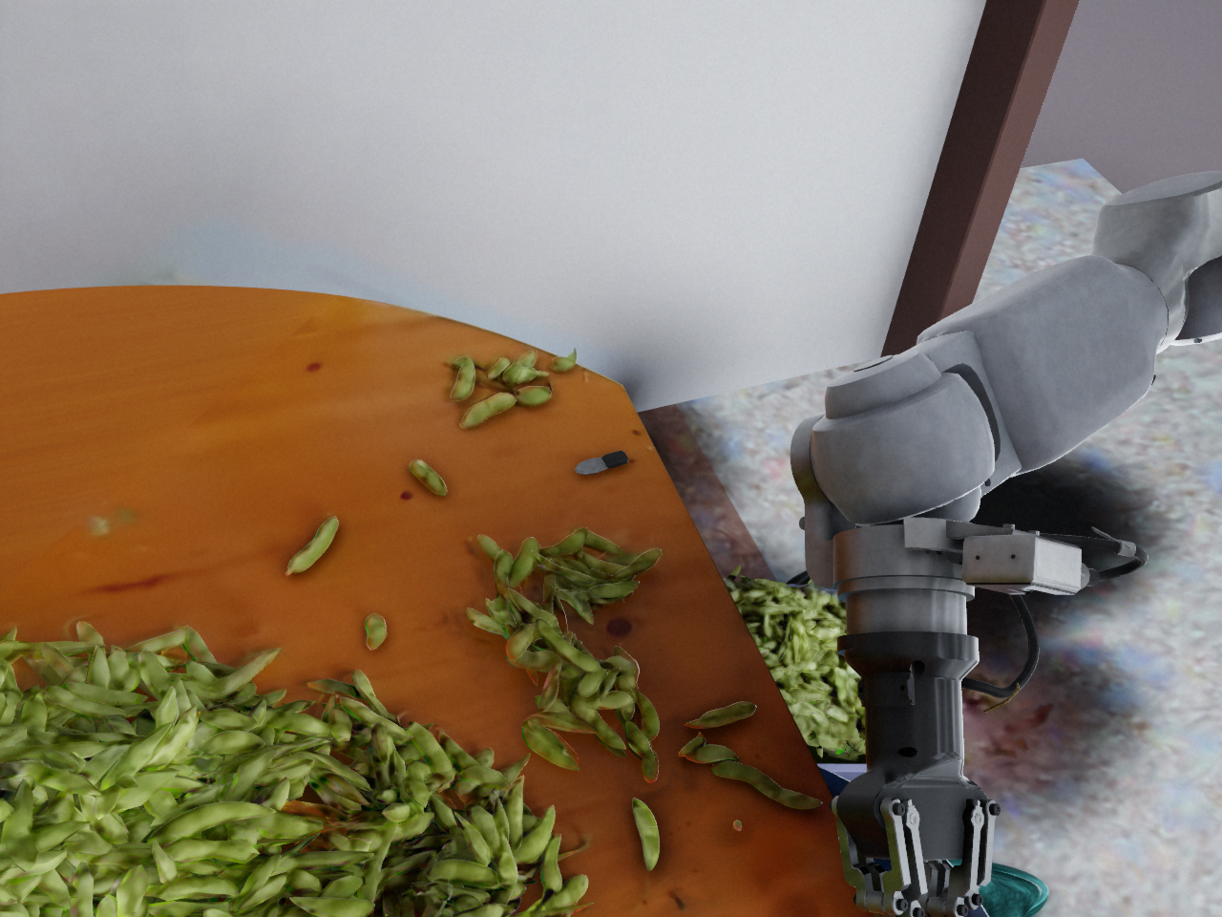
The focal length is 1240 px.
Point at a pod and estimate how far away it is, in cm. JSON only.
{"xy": [482, 874], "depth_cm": 67.2}
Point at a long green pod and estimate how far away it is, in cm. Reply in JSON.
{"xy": [740, 772], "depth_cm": 74.7}
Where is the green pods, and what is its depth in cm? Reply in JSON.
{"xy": [617, 690], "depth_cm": 77.8}
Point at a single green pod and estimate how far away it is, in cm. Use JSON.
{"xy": [316, 545], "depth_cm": 84.0}
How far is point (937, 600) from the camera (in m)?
0.63
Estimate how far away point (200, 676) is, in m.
0.76
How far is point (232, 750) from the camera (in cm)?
70.3
